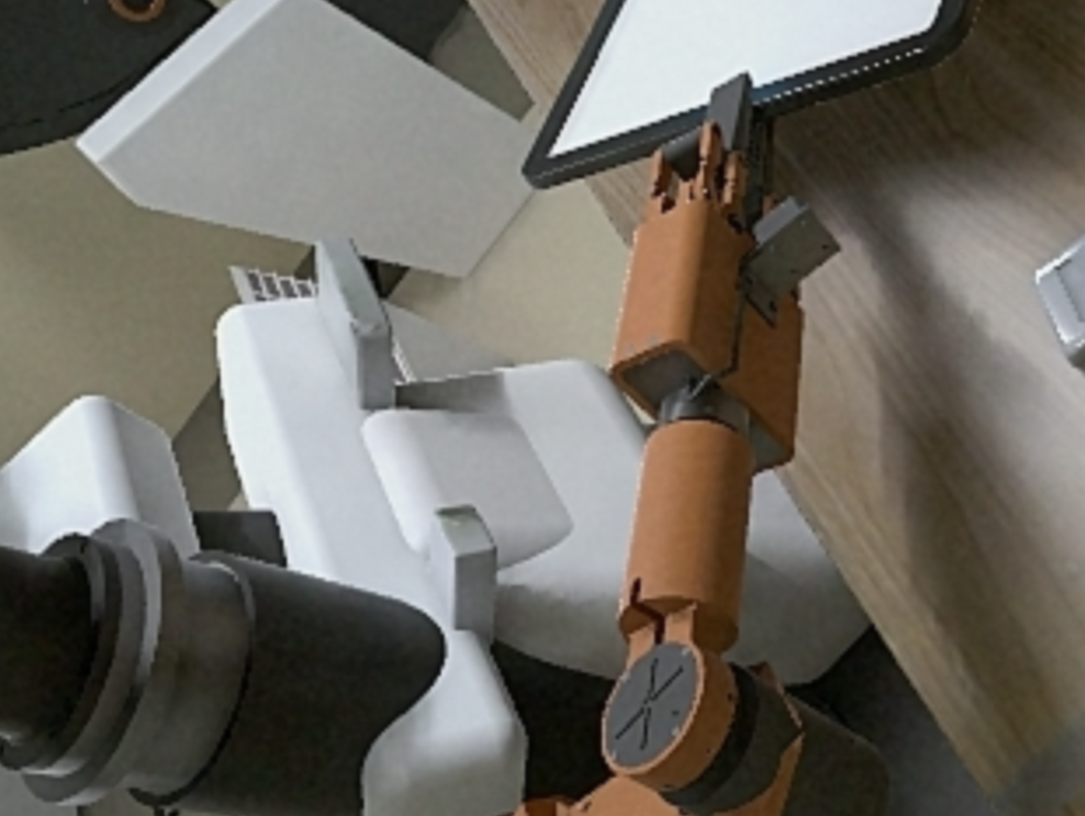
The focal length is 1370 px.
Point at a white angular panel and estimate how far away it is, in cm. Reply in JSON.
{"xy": [330, 134], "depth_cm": 220.6}
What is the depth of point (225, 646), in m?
0.781
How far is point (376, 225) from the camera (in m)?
2.353
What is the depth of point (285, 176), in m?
2.221
